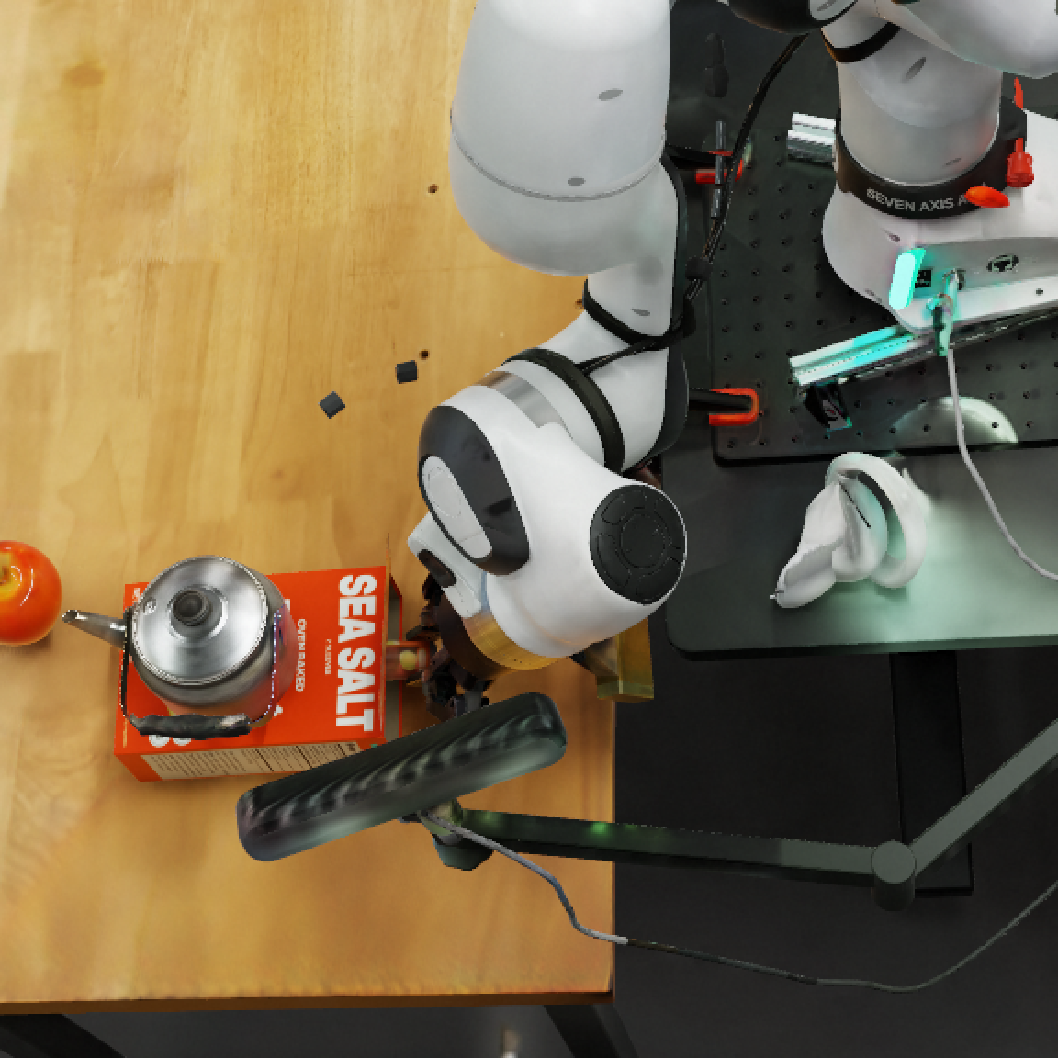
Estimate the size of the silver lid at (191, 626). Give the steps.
Physical size ≈ 9.6 cm
Opposite edges: (150, 668), (249, 569)
Size in the image = √((249 − 150)² + (668 − 569)²) = 140 px
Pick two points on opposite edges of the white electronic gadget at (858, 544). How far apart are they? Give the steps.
Physical size ≈ 9.1 cm
Opposite edges: (804, 521), (918, 569)
Size in the image = √((918 − 804)² + (569 − 521)²) = 124 px
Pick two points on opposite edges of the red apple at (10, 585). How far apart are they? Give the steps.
Physical size ≈ 7.7 cm
Opposite edges: (10, 540), (10, 644)
Size in the image = 644 − 540 = 104 px
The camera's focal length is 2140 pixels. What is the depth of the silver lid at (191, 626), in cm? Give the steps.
Depth = focal length × physical size ÷ size in the image = 2140 × 9.6 ÷ 140 = 146.7 cm
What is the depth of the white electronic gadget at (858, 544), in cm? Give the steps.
Depth = focal length × physical size ÷ size in the image = 2140 × 9.1 ÷ 124 = 157.0 cm
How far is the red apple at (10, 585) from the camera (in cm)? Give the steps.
Depth = focal length × physical size ÷ size in the image = 2140 × 7.7 ÷ 104 = 158.4 cm
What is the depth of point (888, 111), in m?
1.431
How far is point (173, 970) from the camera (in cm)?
150.7
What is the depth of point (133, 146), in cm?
182.9
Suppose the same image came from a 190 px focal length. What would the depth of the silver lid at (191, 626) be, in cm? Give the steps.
Depth = focal length × physical size ÷ size in the image = 190 × 9.6 ÷ 140 = 13.0 cm
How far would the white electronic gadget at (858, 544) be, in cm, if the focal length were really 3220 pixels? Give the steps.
Depth = focal length × physical size ÷ size in the image = 3220 × 9.1 ÷ 124 = 236.3 cm
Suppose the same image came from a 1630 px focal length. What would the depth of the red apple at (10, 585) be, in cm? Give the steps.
Depth = focal length × physical size ÷ size in the image = 1630 × 7.7 ÷ 104 = 120.7 cm
